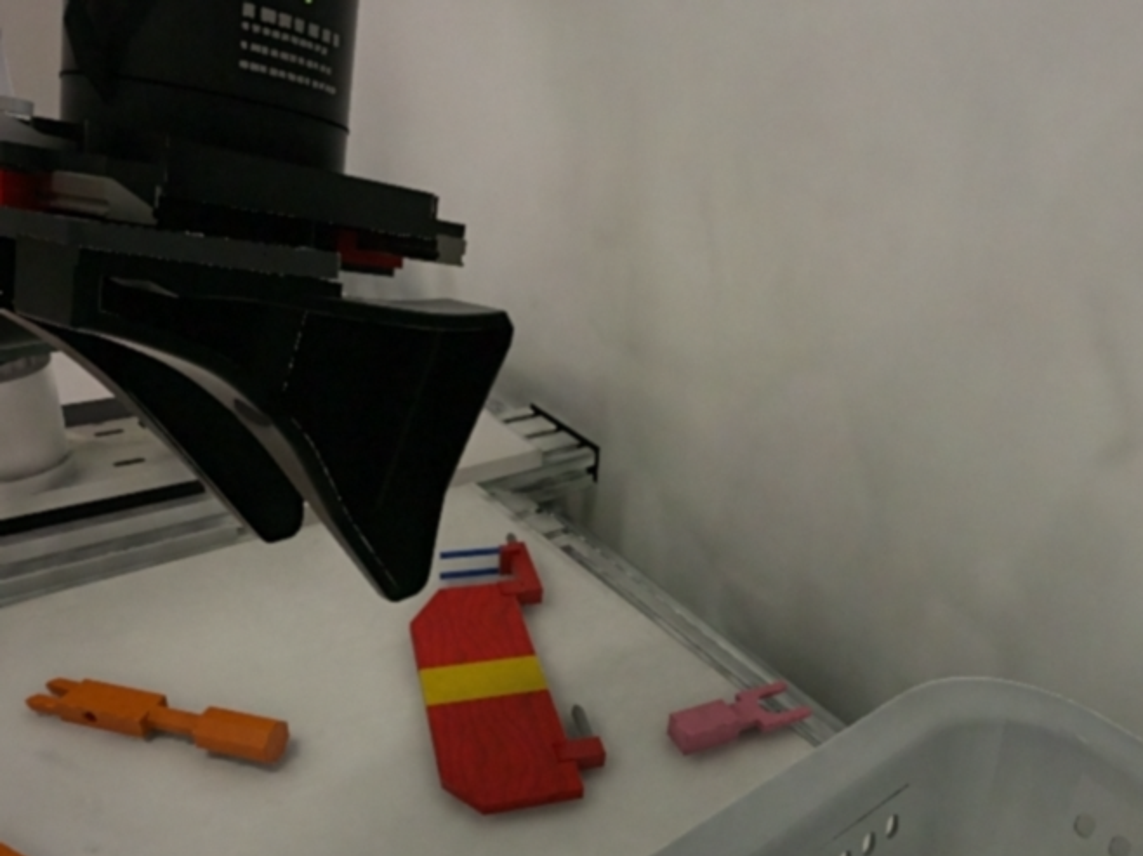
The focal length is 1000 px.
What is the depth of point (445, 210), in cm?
81.6
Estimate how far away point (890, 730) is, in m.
0.307
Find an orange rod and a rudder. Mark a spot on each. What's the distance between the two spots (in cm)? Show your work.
Orange rod: pixel (101, 698), depth ≈ 41.7 cm
Rudder: pixel (482, 684), depth ≈ 45.5 cm
Difference across the image ≈ 15.1 cm
Depth difference = 45.5 − 41.7 = 3.8 cm
Straight-line distance = √(difference across the image² + depth difference²) = √(15.1² + 3.8²) = 15.6 cm
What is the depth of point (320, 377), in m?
0.223
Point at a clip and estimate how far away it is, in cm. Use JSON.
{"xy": [716, 717], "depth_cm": 44.8}
